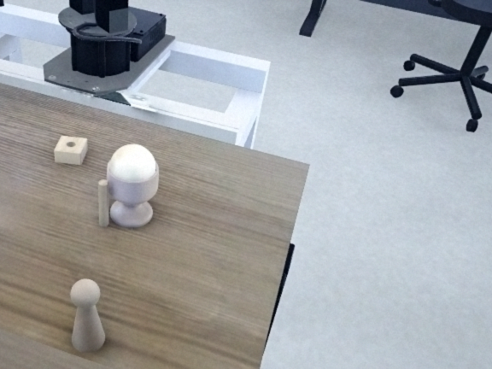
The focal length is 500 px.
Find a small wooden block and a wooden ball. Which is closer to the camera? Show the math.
Small wooden block: pixel (64, 148), depth ~ 54.1 cm
Wooden ball: pixel (125, 161), depth ~ 43.9 cm
Comparison: 43.9 < 54.1
Closer to the camera: wooden ball
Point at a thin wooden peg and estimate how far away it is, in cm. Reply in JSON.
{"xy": [105, 189], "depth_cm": 44.8}
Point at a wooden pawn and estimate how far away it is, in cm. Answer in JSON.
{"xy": [89, 325], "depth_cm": 35.8}
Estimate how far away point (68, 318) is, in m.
0.393
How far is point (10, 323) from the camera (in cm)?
38.4
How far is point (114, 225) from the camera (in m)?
0.479
